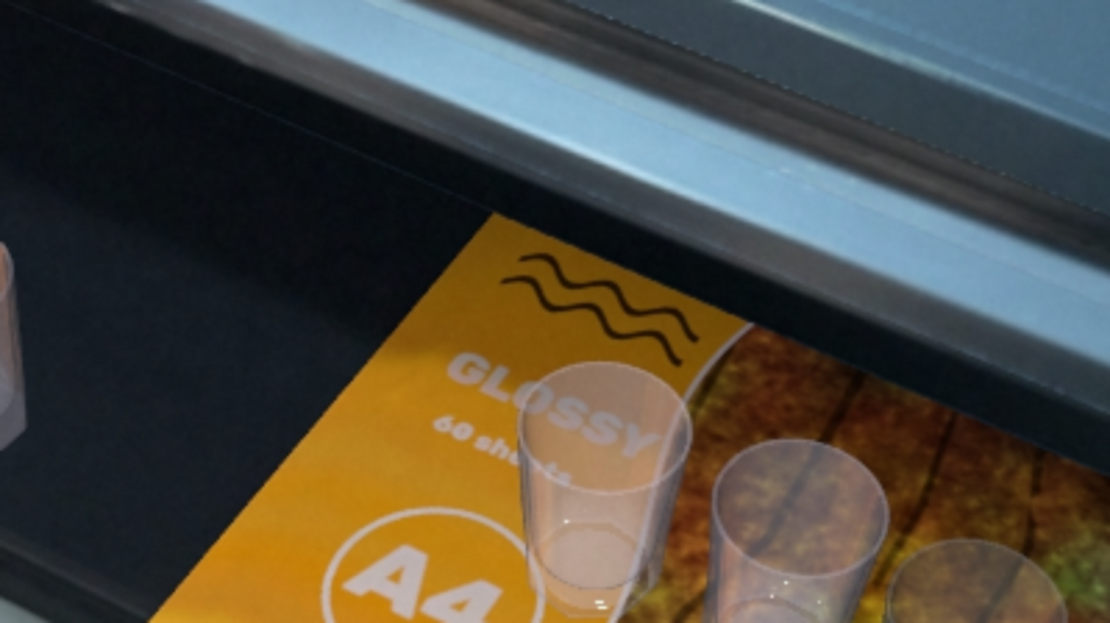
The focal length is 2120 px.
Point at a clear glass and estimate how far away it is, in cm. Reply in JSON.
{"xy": [941, 593], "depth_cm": 61.6}
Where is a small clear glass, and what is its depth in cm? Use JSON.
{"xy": [780, 596], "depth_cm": 59.6}
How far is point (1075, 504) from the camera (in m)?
0.71
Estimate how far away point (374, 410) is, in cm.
70.6
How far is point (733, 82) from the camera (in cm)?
42.5
